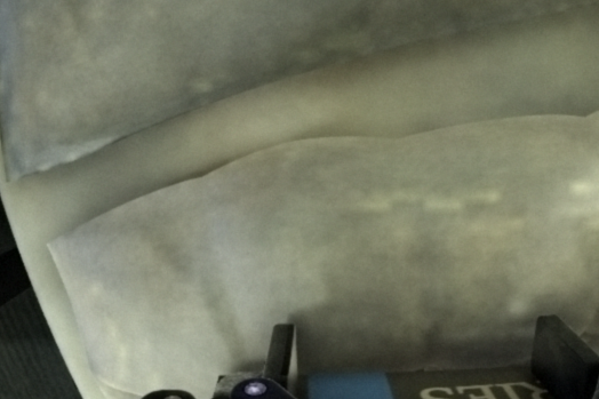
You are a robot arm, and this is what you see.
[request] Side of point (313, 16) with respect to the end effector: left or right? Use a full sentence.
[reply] To bring the tool in line with point (313, 16), nudge it left.
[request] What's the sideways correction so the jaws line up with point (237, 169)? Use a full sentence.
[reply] The horizontal offset in the image from the tool tip to point (237, 169) is 0.061 meters left.
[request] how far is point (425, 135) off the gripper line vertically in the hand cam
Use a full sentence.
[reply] In the gripper's frame, point (425, 135) sits relative to its pointing line, up or down, at 0.065 meters up.
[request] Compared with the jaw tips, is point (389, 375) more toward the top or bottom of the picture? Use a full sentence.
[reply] Point (389, 375) is closer to the bottom edge than the jaw tips.
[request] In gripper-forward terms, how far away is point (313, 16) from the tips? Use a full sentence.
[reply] The approach depth from the fingertips to point (313, 16) is about 0.010 meters.
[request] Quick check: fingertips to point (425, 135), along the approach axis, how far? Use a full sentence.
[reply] The fingertips would come level with point (425, 135) after a forward move of 0.007 meters.
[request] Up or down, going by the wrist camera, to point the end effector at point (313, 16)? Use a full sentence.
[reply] In the wrist camera image, pointing straight at point (313, 16) requires the gripper to move up.
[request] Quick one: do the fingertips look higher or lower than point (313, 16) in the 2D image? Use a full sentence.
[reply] In the 2D image, the fingertips appear lower than point (313, 16).
